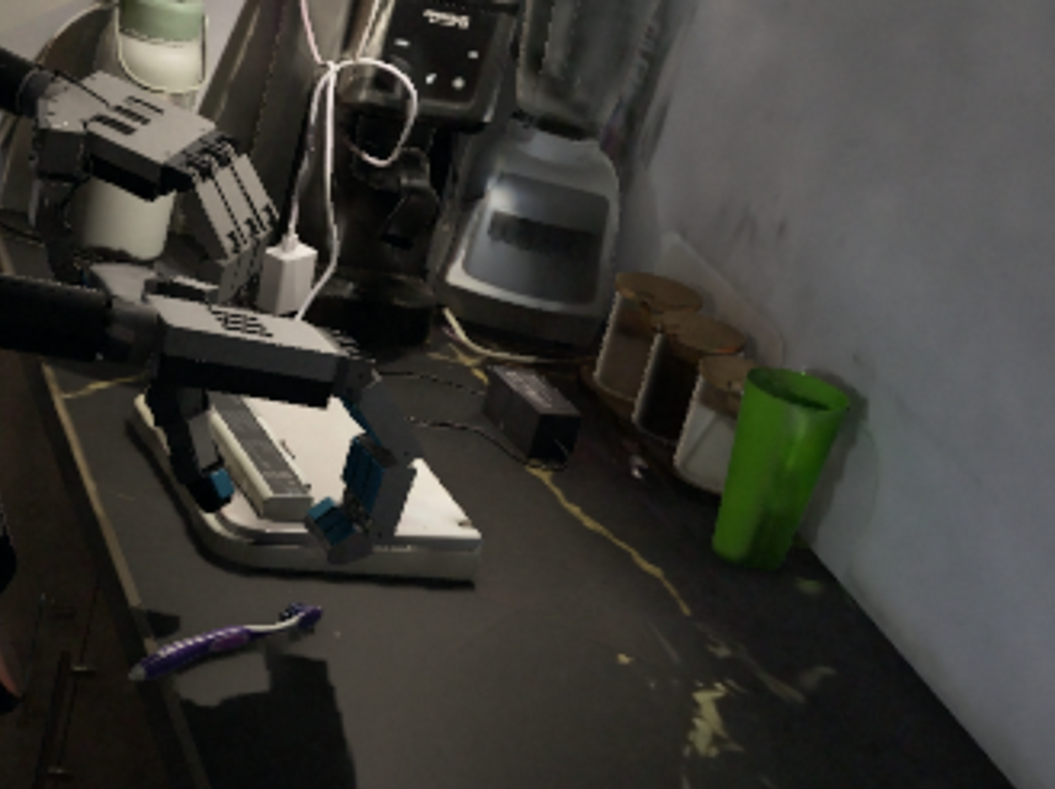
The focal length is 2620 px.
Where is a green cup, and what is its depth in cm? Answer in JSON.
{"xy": [787, 447], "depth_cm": 208.1}
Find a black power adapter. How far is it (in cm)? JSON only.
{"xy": [514, 399], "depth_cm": 225.0}
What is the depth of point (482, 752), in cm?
171.9
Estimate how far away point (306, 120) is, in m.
2.356
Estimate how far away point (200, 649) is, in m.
1.727
